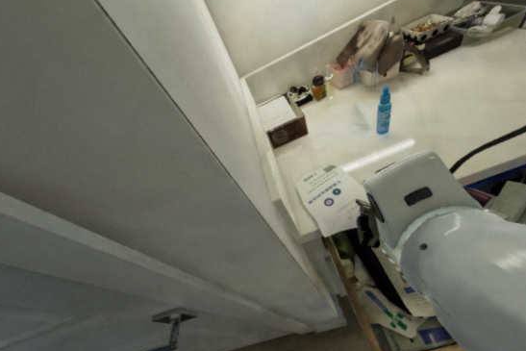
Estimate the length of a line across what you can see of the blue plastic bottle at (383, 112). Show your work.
Actual size ≈ 10.0 cm
Edge pixels: (382, 134), (384, 97)
Size in pixels = sqrt((384 - 382)^2 + (134 - 97)^2) = 37 px
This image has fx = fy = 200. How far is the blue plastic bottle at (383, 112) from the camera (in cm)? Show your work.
Depth = focal length * actual size / size in pixels = 200 * 10.0 / 37 = 54.1 cm
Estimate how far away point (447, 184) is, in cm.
16.8
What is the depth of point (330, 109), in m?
0.702
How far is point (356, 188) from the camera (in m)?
0.470
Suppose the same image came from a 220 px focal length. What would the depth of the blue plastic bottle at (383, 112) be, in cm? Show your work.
Depth = focal length * actual size / size in pixels = 220 * 10.0 / 37 = 59.5 cm
